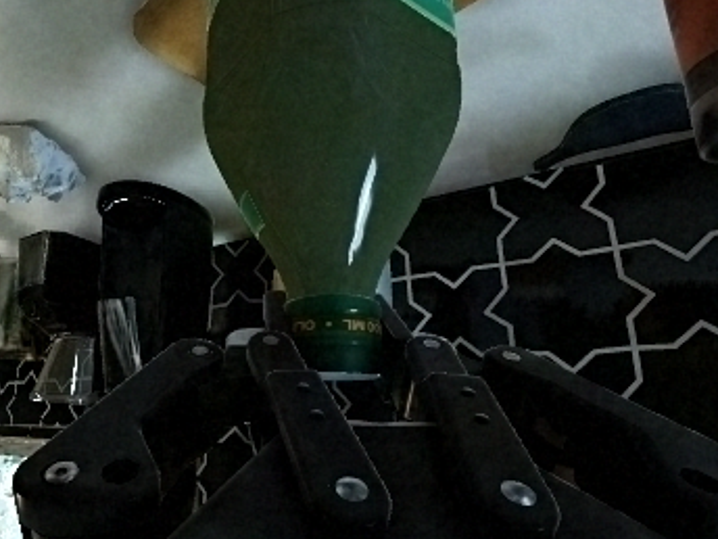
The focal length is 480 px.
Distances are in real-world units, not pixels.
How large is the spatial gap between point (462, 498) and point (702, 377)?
54.3cm

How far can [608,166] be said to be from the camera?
2.042 feet

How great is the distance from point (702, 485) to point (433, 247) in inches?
22.24

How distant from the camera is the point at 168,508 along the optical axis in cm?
48.5

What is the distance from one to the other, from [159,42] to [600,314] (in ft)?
1.669

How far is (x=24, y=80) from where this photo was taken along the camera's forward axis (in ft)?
1.253

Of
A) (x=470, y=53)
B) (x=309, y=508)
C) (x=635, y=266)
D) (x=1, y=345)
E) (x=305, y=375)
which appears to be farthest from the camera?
(x=1, y=345)

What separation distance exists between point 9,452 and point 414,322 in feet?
3.195

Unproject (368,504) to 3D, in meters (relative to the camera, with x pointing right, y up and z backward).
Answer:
(0.001, -0.034, -0.069)

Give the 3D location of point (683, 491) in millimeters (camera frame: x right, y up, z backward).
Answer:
(52, -38, -94)

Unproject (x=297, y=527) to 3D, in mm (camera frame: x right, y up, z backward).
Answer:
(-10, -40, -70)

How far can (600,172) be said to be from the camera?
0.623m

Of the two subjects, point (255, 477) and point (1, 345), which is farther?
point (1, 345)

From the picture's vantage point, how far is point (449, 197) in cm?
67.2

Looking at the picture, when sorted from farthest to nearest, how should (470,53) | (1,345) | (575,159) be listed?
(1,345) > (575,159) > (470,53)

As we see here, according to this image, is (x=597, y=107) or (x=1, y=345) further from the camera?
(x=1, y=345)

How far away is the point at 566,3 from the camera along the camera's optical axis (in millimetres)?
403

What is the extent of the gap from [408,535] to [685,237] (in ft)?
1.943

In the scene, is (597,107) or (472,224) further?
(472,224)

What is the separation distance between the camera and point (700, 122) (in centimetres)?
22.0

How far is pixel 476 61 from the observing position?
1.468 ft

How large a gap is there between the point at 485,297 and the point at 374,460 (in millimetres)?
548

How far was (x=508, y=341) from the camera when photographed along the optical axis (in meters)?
0.598
